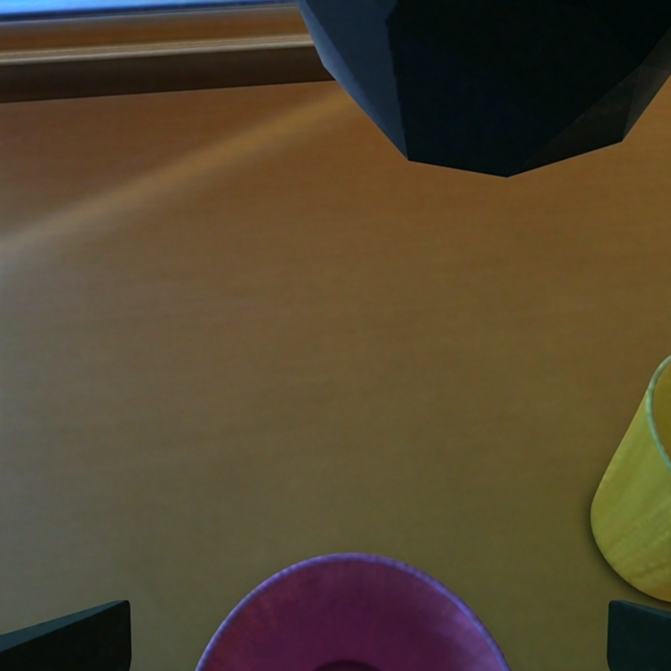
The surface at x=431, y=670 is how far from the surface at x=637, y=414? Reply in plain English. Straight-line distance, the surface at x=637, y=414 to the surface at x=431, y=670: 10.4 centimetres.
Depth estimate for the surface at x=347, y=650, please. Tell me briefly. The camera depth at the surface at x=347, y=650 is 18.9 centimetres.
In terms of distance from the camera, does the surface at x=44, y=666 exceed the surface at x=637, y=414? No.
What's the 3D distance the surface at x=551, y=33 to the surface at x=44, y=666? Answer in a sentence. In the real scene, the surface at x=551, y=33 and the surface at x=44, y=666 are separated by 10.0 centimetres, point to point.
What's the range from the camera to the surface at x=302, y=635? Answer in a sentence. Looking through the camera, the surface at x=302, y=635 is about 16.8 centimetres away.
